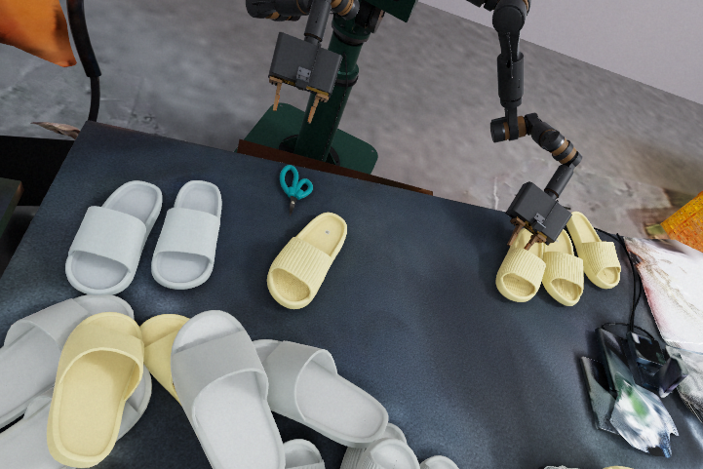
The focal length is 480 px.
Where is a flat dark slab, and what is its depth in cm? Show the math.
Location: (599, 383)
Opposite edges: (593, 359), (612, 434)
Span in pixels = sqrt((612 - 593)^2 + (434 - 359)^2) = 77 px
Physical span: about 16.8 cm
Depth = focal length * physical span / span in pixels = 480 * 16.8 / 77 = 104.7 cm
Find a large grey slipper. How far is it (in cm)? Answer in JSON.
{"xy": [204, 350], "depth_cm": 70.3}
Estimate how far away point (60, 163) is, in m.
1.35
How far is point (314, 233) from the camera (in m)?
1.02
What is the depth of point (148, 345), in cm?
75.8
